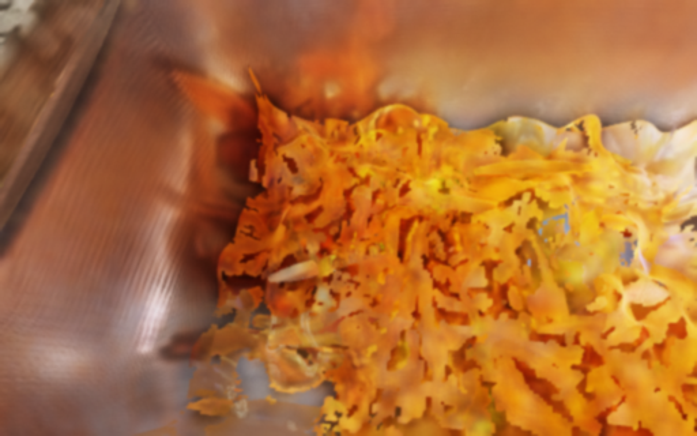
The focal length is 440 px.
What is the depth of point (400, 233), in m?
0.28
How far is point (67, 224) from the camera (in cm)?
16.0
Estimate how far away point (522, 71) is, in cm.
27.1
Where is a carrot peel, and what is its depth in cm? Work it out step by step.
Position in the image: (473, 207)
Opposite edges: (433, 200), (494, 208)
Apparent size = √((494 − 433)² + (208 − 200)²) = 62 px
Physical size ≈ 3.8 cm
Distance from the camera = focal length × physical size ÷ apparent size = 440 × 3.8 ÷ 62 = 27.0 cm
